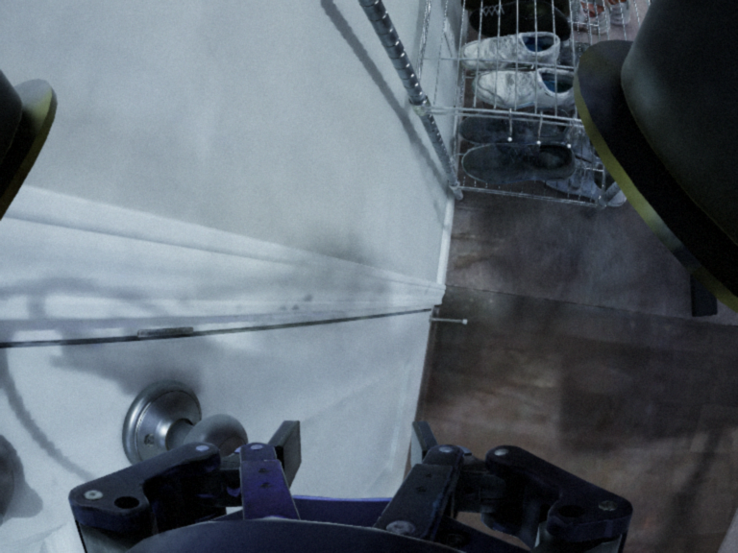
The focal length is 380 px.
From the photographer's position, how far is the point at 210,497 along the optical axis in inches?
4.14

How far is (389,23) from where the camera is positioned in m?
0.351

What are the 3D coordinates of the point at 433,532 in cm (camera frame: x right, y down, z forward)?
(1.3, 5.3, 6.5)

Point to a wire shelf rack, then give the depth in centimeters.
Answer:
(413, 91), 49.1 centimeters

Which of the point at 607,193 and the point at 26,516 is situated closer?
the point at 26,516

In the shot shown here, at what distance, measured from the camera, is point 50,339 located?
140 millimetres

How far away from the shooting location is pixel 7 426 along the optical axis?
112 millimetres

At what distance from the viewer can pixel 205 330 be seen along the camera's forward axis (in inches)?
9.92

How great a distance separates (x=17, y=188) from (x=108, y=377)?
207 millimetres

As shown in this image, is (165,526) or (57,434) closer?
(165,526)

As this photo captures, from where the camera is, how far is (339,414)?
522mm

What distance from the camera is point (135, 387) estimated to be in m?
0.192

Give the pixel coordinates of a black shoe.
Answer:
[553,158]

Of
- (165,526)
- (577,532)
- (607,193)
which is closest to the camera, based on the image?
(577,532)

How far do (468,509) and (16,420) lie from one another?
201mm

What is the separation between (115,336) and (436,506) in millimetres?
191

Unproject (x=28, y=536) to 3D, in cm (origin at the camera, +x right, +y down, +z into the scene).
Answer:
(-18.1, 13.8, 10.9)

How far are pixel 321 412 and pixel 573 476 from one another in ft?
1.394

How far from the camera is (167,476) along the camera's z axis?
0.090m
